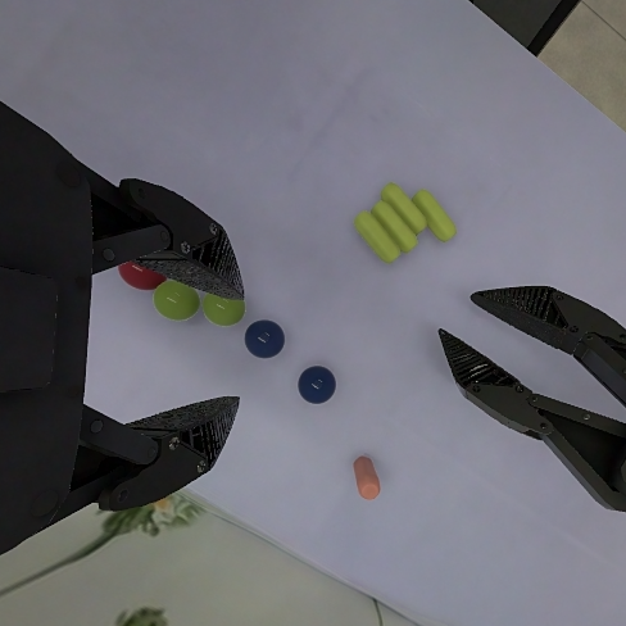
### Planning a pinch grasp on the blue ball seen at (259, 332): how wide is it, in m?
About 0.033 m.

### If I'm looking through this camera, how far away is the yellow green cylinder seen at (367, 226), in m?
About 0.259 m.

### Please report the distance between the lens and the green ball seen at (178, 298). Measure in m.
About 0.233 m.

